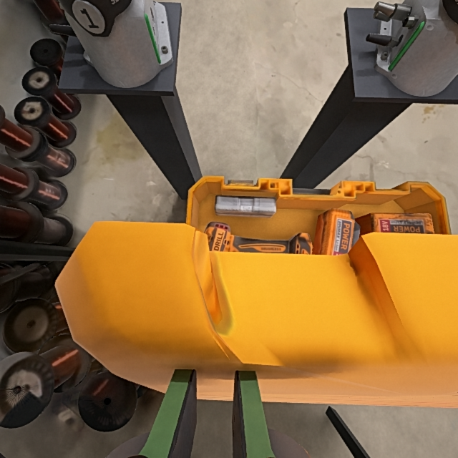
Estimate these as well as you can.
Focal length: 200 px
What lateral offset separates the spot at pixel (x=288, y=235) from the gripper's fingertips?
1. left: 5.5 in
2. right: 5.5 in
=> 2. right: 5.5 in
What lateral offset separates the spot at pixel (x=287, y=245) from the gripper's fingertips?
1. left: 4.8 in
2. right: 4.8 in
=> 2. right: 4.8 in
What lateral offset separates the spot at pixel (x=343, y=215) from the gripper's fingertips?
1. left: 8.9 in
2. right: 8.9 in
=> 2. right: 8.9 in
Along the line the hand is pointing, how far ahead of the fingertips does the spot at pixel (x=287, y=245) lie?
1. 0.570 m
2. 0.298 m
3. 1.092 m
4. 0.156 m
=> 2. 0.298 m
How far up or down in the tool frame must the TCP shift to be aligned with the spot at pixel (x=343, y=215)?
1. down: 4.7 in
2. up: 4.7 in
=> 2. up: 4.7 in
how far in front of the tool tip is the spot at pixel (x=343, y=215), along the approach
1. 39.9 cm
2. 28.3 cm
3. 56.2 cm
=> 2. 28.3 cm
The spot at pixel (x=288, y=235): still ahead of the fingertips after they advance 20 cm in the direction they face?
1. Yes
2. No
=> 1. Yes
